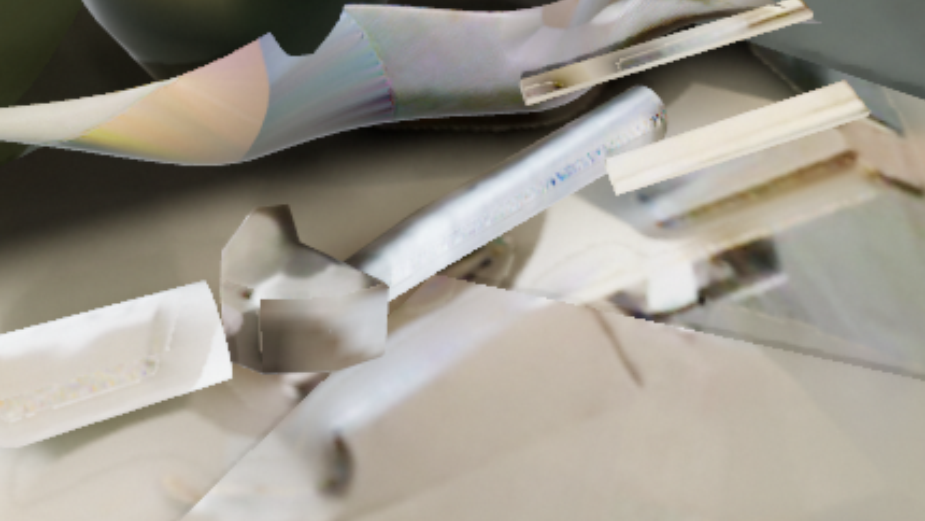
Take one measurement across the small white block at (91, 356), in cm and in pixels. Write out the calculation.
Actual size ≈ 4.4 cm
Opposite edges: (80, 314), (109, 417)
Size in pixels = √((109 - 80)² + (417 - 314)²) = 107 px
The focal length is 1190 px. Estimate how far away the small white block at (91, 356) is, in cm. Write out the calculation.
Distance from the camera = focal length · actual size / size in pixels = 1190 · 4.4 / 107 = 48.9 cm
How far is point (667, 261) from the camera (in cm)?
59.7
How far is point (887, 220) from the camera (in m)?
0.634
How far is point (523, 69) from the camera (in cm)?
59.4
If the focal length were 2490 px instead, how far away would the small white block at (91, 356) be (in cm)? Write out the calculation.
Distance from the camera = focal length · actual size / size in pixels = 2490 · 4.4 / 107 = 102.4 cm
